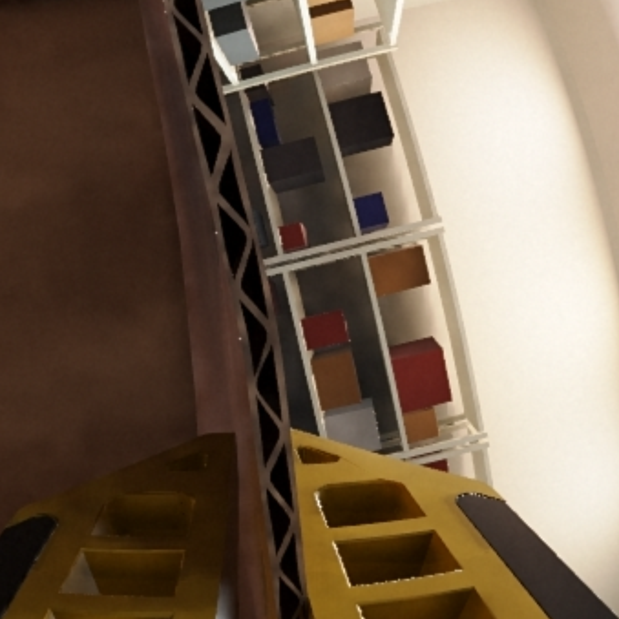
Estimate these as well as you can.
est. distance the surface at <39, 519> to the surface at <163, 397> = 32.2 cm
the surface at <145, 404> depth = 37.4 cm
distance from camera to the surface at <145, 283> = 36.2 cm
